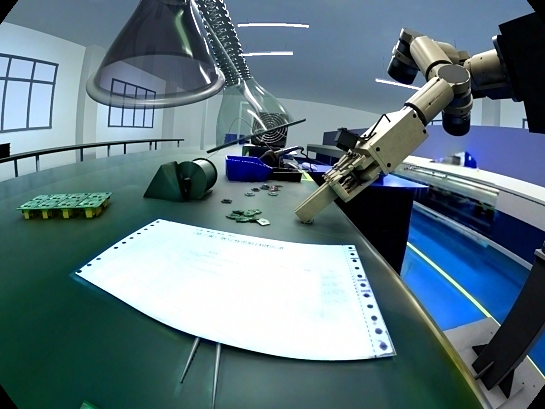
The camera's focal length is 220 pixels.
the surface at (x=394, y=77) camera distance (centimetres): 45
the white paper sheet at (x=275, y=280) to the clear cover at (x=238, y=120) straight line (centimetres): 24
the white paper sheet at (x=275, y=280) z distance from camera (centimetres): 16
